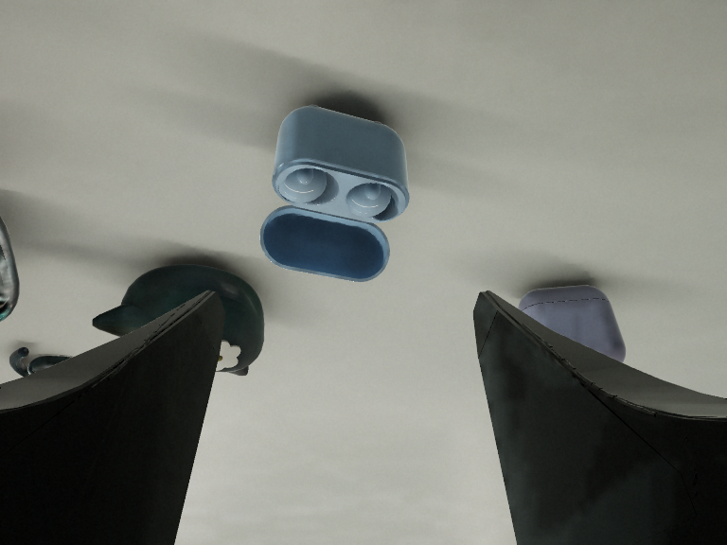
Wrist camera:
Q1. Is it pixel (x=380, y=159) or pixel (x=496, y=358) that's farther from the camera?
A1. pixel (x=380, y=159)

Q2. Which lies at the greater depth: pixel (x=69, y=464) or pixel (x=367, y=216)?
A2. pixel (x=367, y=216)

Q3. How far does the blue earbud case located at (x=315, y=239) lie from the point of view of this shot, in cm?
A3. 19

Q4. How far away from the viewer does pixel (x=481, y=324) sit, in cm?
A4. 14

